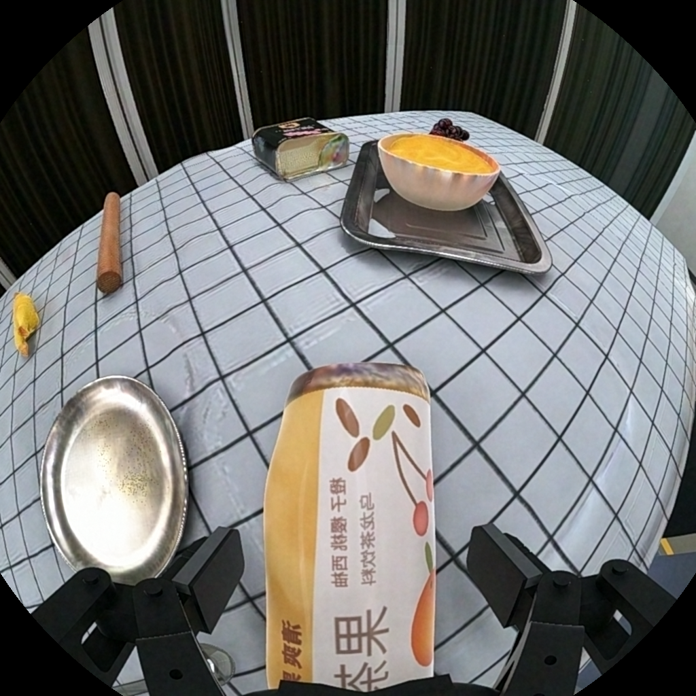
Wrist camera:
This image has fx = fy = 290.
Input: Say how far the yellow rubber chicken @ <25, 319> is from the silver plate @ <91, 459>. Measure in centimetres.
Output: 19.9cm
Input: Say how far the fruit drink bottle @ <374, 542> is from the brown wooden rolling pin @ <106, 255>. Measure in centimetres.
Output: 30.0cm
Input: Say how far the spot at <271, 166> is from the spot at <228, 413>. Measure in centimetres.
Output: 28.5cm
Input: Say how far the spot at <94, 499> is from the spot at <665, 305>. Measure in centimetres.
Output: 60.4cm
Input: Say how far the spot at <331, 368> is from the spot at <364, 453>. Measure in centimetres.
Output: 3.0cm
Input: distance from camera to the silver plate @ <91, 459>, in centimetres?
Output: 12.2cm
